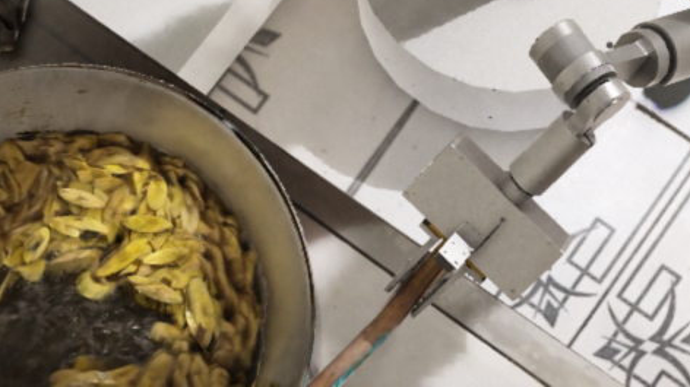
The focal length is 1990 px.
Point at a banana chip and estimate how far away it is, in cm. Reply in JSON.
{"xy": [152, 288], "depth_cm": 227.3}
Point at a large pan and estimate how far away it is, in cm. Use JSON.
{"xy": [268, 216], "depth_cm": 227.8}
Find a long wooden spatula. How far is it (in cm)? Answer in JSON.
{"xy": [392, 323], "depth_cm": 213.7}
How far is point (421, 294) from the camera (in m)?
2.15
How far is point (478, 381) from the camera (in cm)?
242.1
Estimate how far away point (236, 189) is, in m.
2.30
